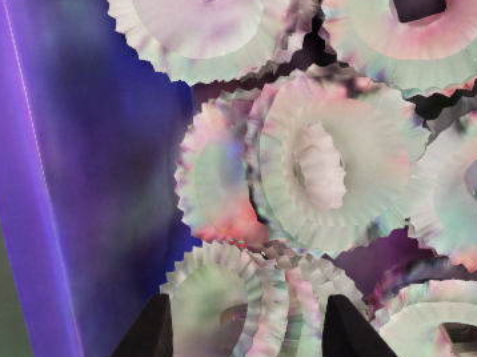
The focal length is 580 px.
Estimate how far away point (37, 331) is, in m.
0.191
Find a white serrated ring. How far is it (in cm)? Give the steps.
Location: (231, 23)
Edge pixels: (116, 28), (295, 28)
Apparent size = 295 - 116 = 179 px
Real size ≈ 6.0 cm
Depth = focal length × real size / apparent size = 580 × 6.0 / 179 = 19.4 cm
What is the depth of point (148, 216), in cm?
22.5
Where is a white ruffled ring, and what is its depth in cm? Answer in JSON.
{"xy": [220, 284], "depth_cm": 21.4}
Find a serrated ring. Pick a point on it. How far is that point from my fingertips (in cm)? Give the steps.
Where the fingertips would meet: at (248, 316), depth ≈ 11.0 cm
Serrated ring: at (367, 121), depth ≈ 19.8 cm
Forward = object depth - fingertip depth = 19.8 - 11.0 = 8.8 cm
Right of the fingertips ≈ 4.4 cm
Down from the fingertips ≈ -5.3 cm
Total distance = √(forward² + right² + down²) = √(8.8² + 4.4² + (-5.3)²) = 11.2 cm
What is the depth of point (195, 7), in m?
0.206
